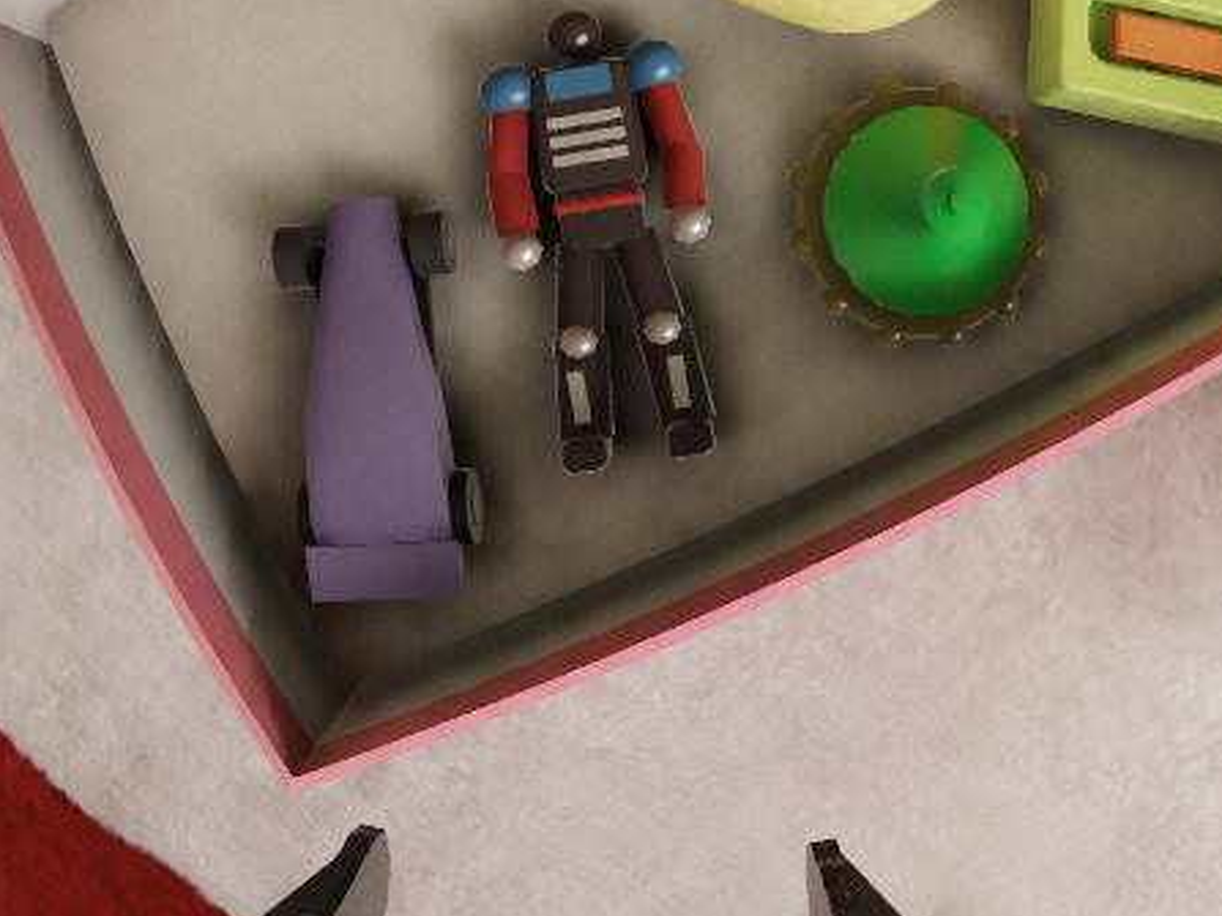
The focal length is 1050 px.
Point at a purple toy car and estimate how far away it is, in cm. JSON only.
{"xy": [414, 520], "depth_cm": 17.6}
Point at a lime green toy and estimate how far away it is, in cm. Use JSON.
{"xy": [1163, 56], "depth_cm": 16.9}
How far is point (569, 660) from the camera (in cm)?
16.5
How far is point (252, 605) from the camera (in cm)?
18.4
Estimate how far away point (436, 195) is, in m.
0.190
